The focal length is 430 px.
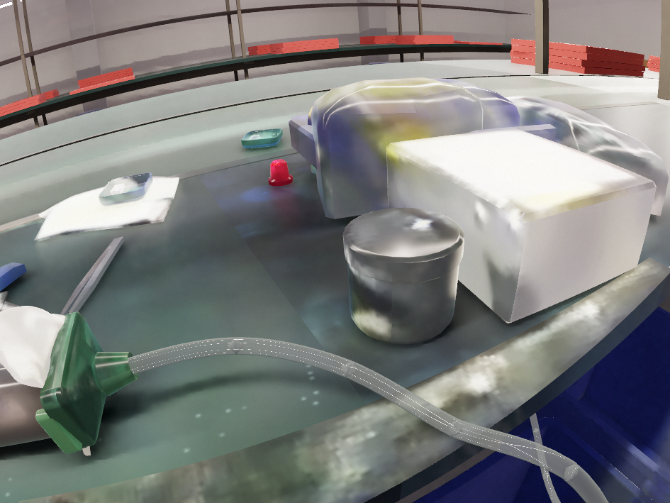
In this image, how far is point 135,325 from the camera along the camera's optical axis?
16.2 centimetres

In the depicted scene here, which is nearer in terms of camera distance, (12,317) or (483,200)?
(12,317)

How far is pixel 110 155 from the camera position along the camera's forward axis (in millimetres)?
466

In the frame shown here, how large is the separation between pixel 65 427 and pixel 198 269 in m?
0.114

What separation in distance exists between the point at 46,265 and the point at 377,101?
8.42 inches

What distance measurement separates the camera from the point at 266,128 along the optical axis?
495 millimetres

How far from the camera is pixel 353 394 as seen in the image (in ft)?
0.416

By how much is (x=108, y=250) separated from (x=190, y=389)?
12.9 centimetres

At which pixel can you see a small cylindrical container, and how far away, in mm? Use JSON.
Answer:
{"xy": [391, 282], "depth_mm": 131}

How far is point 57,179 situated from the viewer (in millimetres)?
400

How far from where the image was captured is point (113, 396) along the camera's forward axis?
0.126 meters

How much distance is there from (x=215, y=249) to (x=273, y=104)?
0.508 meters

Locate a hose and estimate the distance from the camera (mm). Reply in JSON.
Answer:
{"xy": [528, 449], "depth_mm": 92}

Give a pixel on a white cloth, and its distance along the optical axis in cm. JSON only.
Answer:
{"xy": [61, 223], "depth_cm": 26.3}

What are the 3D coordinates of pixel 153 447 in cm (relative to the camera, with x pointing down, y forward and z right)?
(5.8, 10.9, -5.3)

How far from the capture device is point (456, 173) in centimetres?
16.4

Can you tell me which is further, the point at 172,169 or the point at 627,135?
the point at 172,169

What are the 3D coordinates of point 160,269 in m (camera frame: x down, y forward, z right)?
(0.009, 0.202, -0.088)

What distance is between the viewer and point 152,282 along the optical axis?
7.54 inches

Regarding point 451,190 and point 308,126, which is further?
point 308,126
